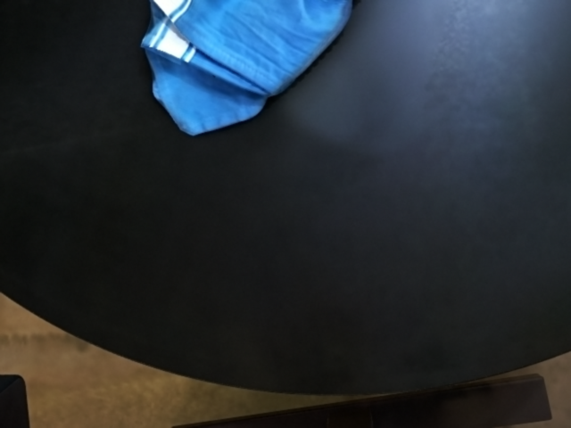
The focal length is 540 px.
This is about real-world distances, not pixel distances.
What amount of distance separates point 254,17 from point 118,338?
1.003 feet

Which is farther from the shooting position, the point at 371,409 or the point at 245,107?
the point at 371,409

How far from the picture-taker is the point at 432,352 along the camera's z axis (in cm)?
45.7

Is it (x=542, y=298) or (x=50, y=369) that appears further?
(x=50, y=369)

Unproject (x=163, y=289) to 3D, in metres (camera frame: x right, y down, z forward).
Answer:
(-0.109, 0.068, 0.483)

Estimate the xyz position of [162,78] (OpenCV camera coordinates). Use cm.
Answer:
(-10.9, -12.1, 47.8)

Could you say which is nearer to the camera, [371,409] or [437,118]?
[437,118]

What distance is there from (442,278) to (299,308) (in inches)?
4.95

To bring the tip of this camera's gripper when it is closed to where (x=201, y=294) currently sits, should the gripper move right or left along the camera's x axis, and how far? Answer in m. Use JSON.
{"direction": "left", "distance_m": 0.081}

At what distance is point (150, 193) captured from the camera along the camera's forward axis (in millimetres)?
487

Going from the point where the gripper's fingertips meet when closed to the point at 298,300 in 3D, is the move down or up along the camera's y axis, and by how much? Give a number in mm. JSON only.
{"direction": "down", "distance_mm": 44}

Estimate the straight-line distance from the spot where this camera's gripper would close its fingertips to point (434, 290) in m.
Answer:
0.385

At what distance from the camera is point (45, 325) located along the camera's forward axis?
1.288 meters

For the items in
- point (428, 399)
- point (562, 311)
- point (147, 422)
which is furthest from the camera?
point (147, 422)

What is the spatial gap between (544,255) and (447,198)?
93 mm

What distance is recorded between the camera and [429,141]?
0.463m

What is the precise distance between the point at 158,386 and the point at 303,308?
90.4 cm

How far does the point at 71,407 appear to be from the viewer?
127.5cm

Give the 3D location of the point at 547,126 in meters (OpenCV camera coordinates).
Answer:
(0.221, -0.074, 0.453)

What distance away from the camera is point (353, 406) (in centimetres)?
101.2

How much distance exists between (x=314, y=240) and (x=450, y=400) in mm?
672

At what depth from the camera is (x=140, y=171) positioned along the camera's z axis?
0.489 meters

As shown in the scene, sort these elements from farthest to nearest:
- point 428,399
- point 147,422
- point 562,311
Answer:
point 147,422 > point 428,399 > point 562,311

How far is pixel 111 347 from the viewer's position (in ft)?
1.597

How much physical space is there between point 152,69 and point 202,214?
0.138 metres

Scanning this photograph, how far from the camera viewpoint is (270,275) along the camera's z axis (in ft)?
1.554

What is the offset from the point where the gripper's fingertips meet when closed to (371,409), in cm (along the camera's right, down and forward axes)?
(15.6, 33.5, 91.3)
